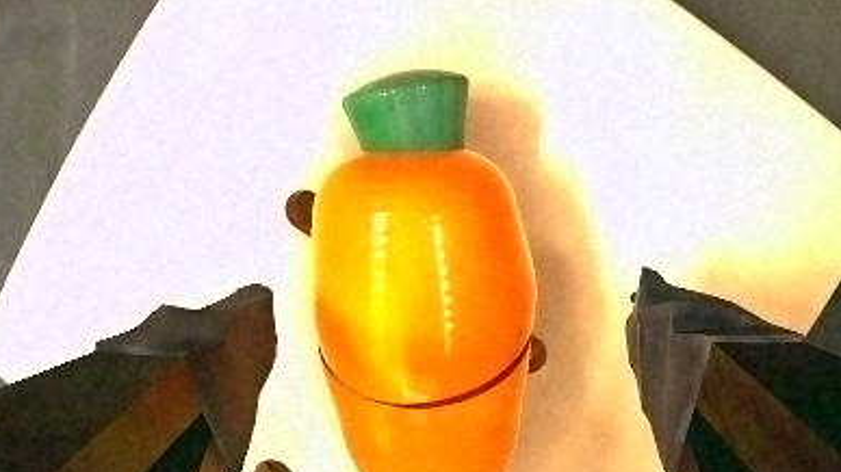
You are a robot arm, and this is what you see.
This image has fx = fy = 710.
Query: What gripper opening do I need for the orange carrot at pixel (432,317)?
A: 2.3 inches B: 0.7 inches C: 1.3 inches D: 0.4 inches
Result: C
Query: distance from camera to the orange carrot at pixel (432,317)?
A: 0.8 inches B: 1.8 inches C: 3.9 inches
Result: C
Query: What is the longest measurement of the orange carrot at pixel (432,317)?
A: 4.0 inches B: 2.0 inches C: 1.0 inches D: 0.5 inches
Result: B
